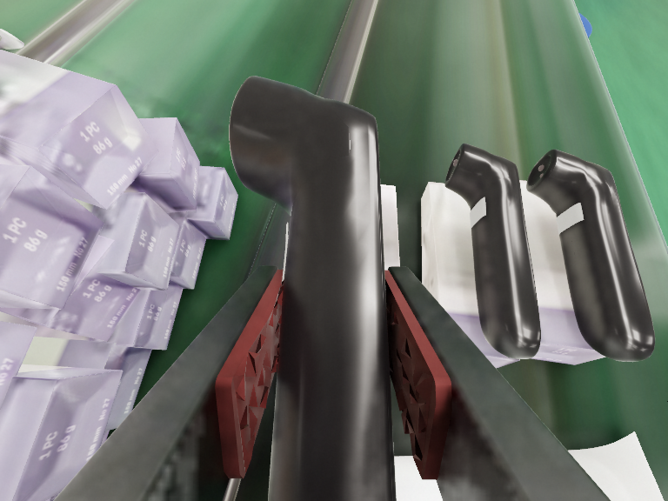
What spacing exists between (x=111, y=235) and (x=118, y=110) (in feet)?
0.22

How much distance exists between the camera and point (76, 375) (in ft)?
0.42

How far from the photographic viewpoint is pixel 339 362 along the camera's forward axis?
2.01 inches

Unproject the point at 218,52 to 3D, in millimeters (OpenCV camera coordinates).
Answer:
(-158, -271, 369)

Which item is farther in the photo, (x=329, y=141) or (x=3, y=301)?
(x=3, y=301)

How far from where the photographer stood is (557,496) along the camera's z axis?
0.068 ft

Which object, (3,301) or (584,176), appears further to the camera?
(584,176)

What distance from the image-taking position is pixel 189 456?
2.7cm

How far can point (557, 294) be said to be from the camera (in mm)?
202

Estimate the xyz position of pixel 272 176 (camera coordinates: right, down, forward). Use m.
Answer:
(-0.017, -0.021, 0.075)

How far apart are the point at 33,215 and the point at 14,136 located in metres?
0.04

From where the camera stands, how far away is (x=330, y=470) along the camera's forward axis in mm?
45

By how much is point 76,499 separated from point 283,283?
0.148 ft

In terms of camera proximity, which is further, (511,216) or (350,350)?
(511,216)

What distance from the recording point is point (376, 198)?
0.206 feet

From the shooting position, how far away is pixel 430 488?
0.469 feet

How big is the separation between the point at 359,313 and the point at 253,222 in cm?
22.6
